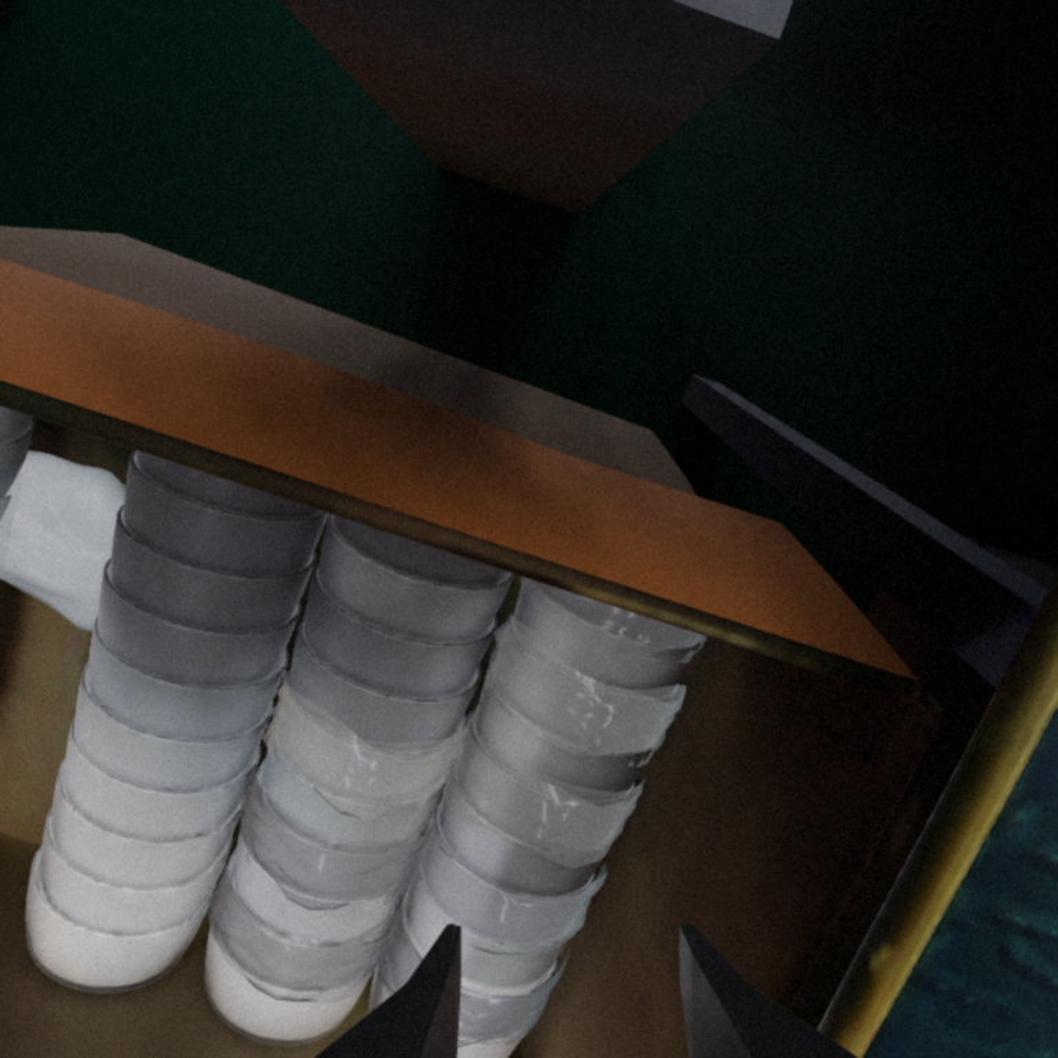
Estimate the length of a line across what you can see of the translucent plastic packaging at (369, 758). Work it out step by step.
Physical size ≈ 11.5 cm
Edge pixels: (267, 728), (446, 781)
Size in the image = sqrt((446 - 267)^2 + (781 - 728)^2) = 187 px
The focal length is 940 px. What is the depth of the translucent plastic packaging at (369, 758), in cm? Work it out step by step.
Distance from the camera = focal length * physical size / size in the image = 940 * 11.5 / 187 = 57.8 cm
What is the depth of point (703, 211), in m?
0.90
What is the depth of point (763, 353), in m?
0.93
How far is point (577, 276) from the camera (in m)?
0.91
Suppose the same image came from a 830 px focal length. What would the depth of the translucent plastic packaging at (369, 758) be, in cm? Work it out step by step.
Distance from the camera = focal length * physical size / size in the image = 830 * 11.5 / 187 = 51.0 cm
